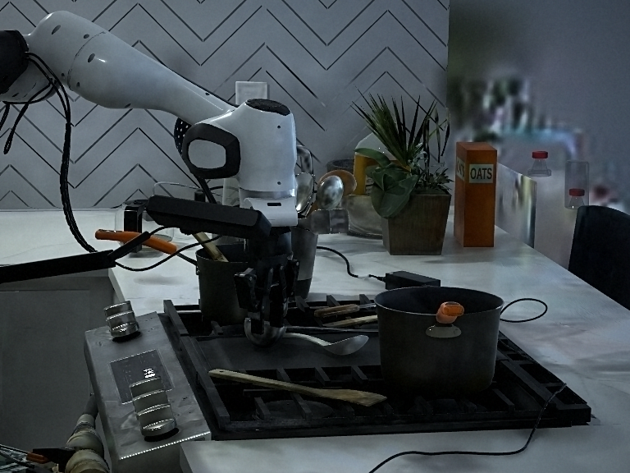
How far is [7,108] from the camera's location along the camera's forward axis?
3.039m

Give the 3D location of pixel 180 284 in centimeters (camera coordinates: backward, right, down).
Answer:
(-354.1, -26.1, 9.3)

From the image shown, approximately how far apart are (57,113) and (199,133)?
1.626 m

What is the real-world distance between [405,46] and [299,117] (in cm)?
31.4

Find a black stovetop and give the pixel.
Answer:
(349,417)

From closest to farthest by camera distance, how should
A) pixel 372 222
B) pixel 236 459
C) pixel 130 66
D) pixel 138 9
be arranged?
1. pixel 236 459
2. pixel 130 66
3. pixel 372 222
4. pixel 138 9

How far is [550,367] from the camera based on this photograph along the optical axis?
9.702 ft

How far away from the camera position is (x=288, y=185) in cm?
273.8

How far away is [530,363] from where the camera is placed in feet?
9.446

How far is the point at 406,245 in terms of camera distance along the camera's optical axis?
12.692 feet

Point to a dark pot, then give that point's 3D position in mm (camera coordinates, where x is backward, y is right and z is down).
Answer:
[434, 346], at (-2622, 172, 159)

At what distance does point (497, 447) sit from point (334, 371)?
1.281 feet

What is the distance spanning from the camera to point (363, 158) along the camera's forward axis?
4.044 metres

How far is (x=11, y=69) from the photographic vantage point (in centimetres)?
283.7

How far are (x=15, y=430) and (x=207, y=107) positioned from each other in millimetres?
1198

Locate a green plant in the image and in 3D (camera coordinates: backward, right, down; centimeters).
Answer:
(404,208), at (-384.4, 18.8, -5.8)

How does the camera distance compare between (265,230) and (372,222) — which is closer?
(265,230)

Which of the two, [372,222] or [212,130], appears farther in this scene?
[372,222]

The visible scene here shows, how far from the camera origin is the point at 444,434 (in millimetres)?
2571

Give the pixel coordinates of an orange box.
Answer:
(472, 202)

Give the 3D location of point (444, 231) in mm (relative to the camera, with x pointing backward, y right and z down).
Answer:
(-3867, 275, -11)
